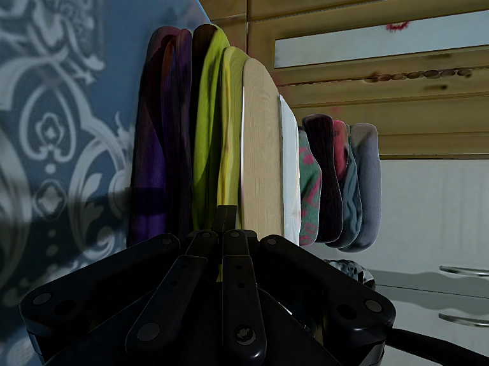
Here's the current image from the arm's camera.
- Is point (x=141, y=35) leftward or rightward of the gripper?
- Left
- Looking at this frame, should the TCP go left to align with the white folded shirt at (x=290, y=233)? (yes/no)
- No
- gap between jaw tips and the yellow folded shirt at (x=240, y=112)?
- ~11.3 centimetres
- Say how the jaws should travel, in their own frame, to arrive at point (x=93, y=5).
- Left: 10.5 centimetres; up: 14.8 centimetres; forward: 6.5 centimetres
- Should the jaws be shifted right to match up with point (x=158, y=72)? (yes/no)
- No
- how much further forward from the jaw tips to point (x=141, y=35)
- ~11.5 centimetres
